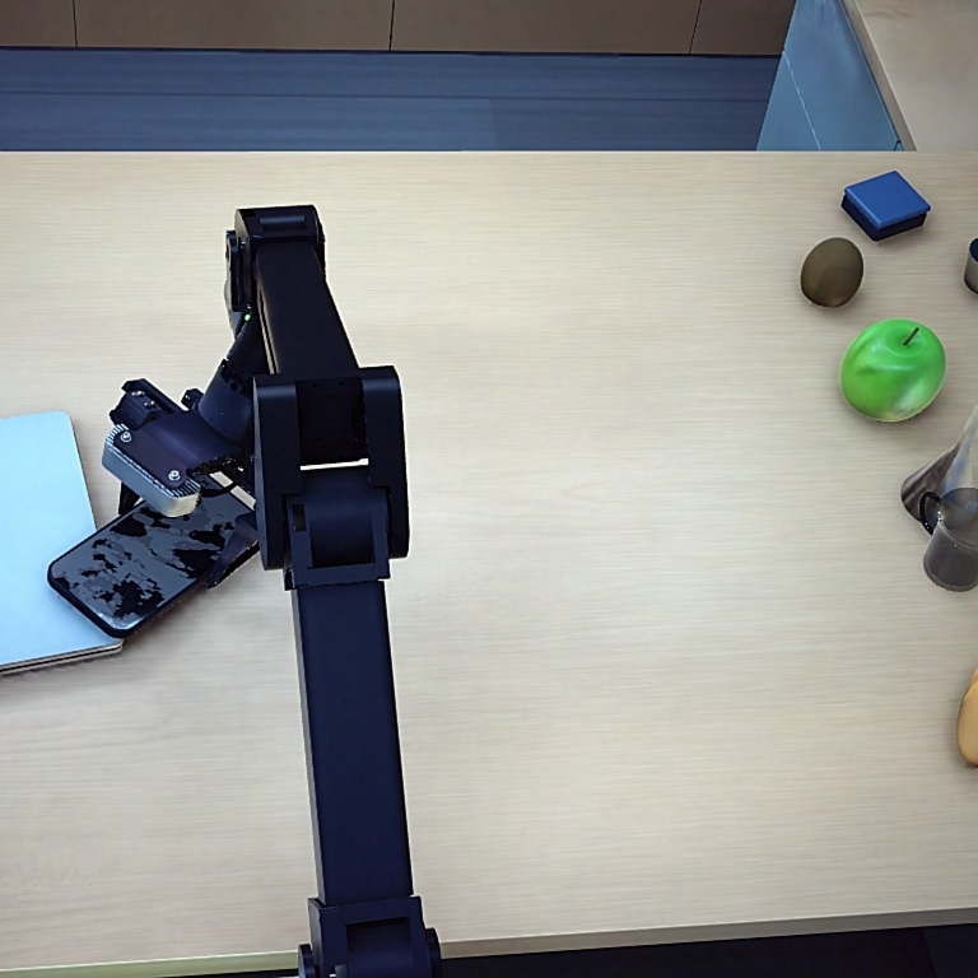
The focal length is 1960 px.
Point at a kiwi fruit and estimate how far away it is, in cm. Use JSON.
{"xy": [829, 270], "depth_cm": 168.6}
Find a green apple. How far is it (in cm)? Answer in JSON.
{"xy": [883, 391], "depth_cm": 160.1}
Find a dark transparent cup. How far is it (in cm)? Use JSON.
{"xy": [958, 554], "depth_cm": 149.0}
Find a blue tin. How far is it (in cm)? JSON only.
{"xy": [878, 236], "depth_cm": 177.1}
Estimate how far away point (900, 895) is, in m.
1.345
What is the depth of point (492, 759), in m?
1.381
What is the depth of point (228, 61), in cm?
302.5
